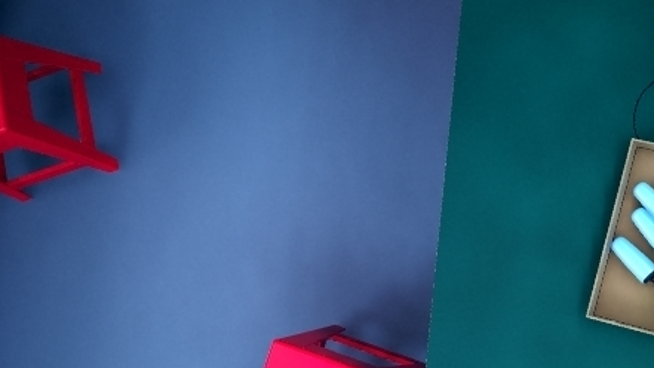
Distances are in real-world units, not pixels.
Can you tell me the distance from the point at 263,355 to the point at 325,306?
0.249 m

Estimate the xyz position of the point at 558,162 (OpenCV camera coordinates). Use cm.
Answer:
(45.7, -4.3, 196.4)

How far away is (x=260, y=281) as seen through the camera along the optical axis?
3.109 m

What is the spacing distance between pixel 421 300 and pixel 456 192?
943 mm

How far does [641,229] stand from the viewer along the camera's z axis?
1857 millimetres

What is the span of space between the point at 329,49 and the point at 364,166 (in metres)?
0.395

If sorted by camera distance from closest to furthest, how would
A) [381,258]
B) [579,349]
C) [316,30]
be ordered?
[579,349]
[381,258]
[316,30]

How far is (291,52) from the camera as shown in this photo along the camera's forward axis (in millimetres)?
3195

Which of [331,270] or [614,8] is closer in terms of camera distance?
[614,8]

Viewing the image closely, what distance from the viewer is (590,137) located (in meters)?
1.949

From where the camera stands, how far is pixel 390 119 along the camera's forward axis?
3040 mm

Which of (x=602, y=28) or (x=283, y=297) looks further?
(x=283, y=297)

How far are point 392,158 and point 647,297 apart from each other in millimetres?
1261

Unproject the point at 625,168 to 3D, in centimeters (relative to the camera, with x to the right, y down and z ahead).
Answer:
(56.0, -2.9, 186.3)

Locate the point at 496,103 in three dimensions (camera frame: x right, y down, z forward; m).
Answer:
(0.343, -0.164, 2.029)

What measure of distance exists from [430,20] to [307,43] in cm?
40.3

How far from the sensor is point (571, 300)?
191.3 centimetres

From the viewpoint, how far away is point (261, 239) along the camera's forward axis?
10.266 feet

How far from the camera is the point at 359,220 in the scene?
302.4 cm

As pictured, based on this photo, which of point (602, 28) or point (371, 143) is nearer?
point (602, 28)

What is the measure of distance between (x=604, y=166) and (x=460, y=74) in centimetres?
35.3

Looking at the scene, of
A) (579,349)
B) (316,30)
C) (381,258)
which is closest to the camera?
(579,349)

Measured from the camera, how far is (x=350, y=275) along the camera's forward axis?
118.36 inches
